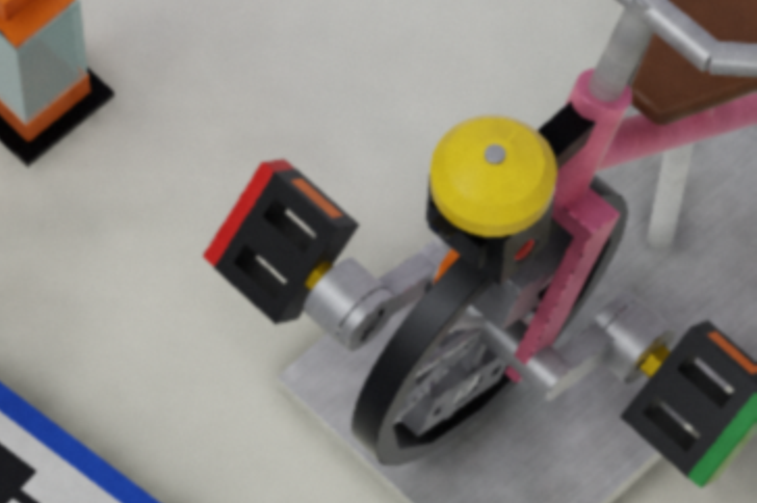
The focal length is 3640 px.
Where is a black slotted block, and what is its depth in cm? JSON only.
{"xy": [308, 254], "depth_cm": 133.3}
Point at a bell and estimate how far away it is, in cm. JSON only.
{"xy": [514, 192], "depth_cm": 121.0}
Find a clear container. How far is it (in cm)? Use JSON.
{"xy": [23, 92], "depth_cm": 144.5}
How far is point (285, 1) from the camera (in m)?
1.504
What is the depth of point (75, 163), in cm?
148.0
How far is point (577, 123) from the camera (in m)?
1.247
